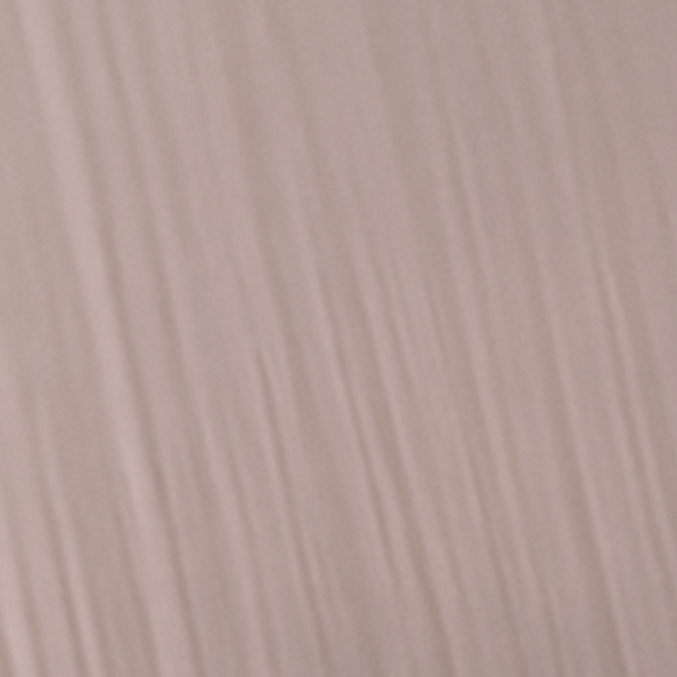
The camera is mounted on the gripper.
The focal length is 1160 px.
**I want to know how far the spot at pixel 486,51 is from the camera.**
About 32.7 cm.

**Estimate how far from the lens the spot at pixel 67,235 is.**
About 27.5 cm.

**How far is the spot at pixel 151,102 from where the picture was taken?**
About 28.7 cm.

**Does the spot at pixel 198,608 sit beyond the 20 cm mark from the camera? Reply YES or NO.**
YES.

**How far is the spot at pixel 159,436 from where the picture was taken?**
About 27.6 cm.

